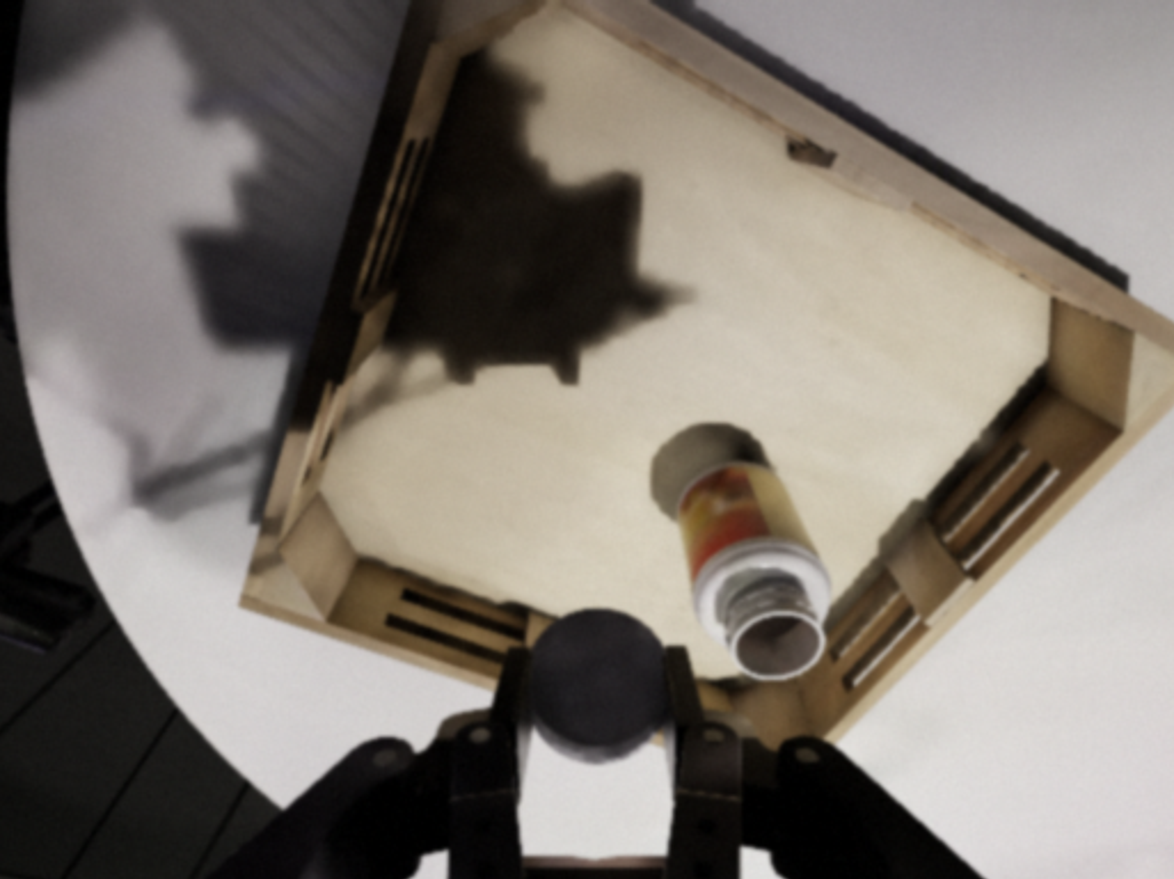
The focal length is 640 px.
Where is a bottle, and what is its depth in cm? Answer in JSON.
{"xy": [744, 612], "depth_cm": 23.6}
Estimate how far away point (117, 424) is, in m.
0.30
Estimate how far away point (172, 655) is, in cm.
37.4
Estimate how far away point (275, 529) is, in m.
0.27
